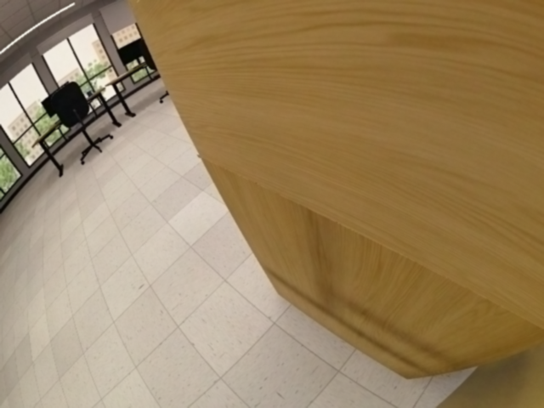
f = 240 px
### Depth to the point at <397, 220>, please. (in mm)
approx. 195 mm

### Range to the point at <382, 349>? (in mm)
approx. 501 mm

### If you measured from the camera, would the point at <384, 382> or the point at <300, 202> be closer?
the point at <300, 202>

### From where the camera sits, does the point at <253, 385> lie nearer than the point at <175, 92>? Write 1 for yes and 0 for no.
0

